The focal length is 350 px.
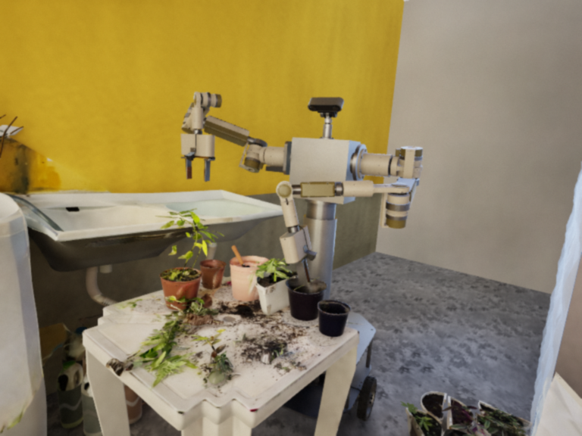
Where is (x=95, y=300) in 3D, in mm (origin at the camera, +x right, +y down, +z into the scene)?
(-895, 377, 1623)

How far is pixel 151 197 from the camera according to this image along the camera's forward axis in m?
1.93

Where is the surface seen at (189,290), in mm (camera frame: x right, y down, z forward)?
(-337, 239, 1169)

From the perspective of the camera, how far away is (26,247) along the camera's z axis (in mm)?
1071

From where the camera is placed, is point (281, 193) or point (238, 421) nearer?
point (238, 421)

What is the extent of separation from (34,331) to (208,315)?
0.56m

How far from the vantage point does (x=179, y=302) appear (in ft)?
3.84

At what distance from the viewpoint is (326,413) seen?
1.24 meters

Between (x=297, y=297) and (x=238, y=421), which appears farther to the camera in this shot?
(x=297, y=297)

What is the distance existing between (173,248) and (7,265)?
44.8cm

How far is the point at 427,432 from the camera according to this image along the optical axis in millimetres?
1520

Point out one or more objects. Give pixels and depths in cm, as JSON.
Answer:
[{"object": "uprooted fern", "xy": [164, 341], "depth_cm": 94.7}, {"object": "curved pale tube", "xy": [89, 285], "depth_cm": 160.2}, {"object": "small black pot", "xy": [332, 316], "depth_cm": 105.3}, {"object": "terracotta pot", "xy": [186, 288], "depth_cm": 116.1}]

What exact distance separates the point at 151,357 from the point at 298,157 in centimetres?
100.6

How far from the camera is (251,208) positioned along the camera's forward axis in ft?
6.99

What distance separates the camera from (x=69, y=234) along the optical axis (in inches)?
43.25

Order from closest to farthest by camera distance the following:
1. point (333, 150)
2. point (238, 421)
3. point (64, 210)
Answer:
point (238, 421) < point (333, 150) < point (64, 210)

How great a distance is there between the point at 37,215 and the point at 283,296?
42.66 inches

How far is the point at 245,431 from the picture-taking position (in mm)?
776
